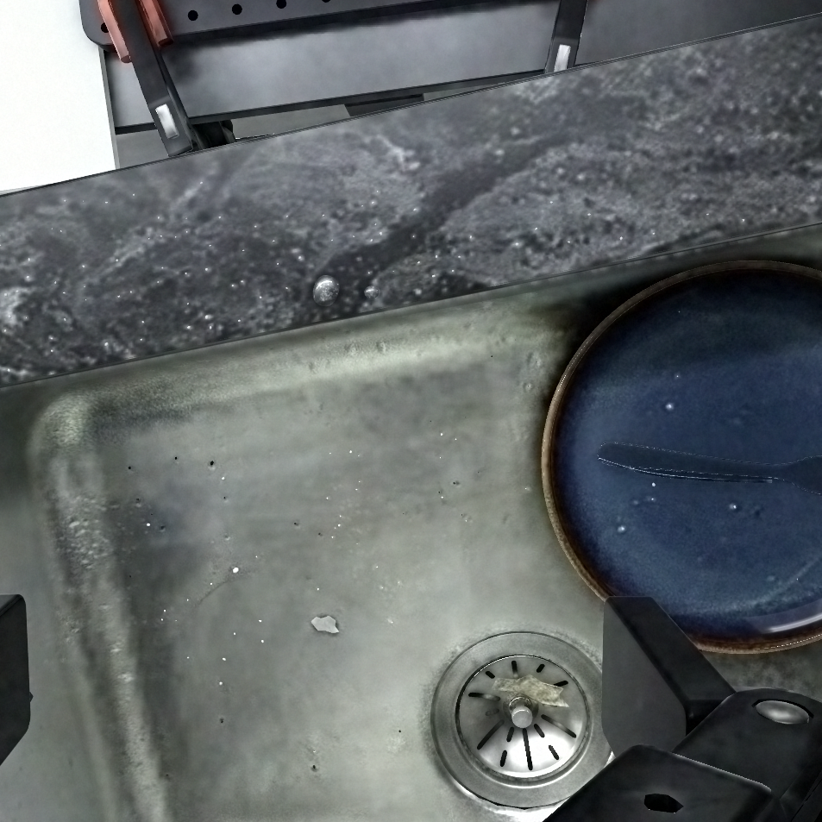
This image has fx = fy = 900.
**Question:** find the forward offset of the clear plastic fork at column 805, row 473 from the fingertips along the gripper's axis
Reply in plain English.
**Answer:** About 14.2 in, forward only.

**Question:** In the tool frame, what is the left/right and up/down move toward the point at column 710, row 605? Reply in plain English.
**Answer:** The in-plane displacement from the gripper axis to the point at column 710, row 605 amounts to 8.0 in to the right and 5.0 in down.

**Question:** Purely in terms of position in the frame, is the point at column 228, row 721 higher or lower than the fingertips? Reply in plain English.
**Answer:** The point at column 228, row 721 is lower in the frame.

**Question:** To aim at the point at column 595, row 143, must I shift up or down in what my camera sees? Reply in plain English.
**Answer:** Up, in the camera frame.

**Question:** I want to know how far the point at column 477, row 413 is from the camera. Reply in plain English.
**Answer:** 21.5 in.

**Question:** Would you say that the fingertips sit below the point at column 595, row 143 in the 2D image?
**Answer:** Yep.

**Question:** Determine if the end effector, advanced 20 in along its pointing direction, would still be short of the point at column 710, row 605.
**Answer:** Nope

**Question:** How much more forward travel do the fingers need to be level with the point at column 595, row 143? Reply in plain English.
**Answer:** Approximately 10.0 in.

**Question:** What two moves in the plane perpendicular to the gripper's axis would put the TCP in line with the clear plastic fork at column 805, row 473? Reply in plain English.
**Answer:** Shift 9.9 in to the right and 1.9 in down.

